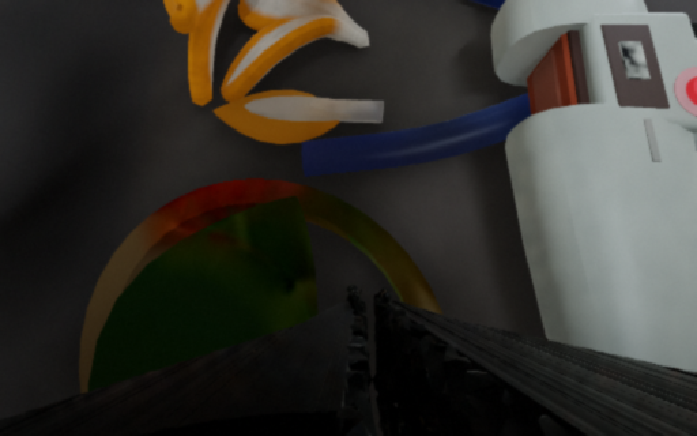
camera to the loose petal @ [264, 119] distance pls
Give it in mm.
The camera is 103 mm from the loose petal @ [264, 119].
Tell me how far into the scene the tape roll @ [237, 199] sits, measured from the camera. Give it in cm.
8.8 cm, roughly.
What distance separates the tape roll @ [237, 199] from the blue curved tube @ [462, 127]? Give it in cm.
Looks like 6.6 cm.
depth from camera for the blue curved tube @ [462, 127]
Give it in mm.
It's 95 mm away.
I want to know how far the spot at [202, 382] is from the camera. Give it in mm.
Estimated at 19 mm.
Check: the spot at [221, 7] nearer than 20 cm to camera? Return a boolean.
true
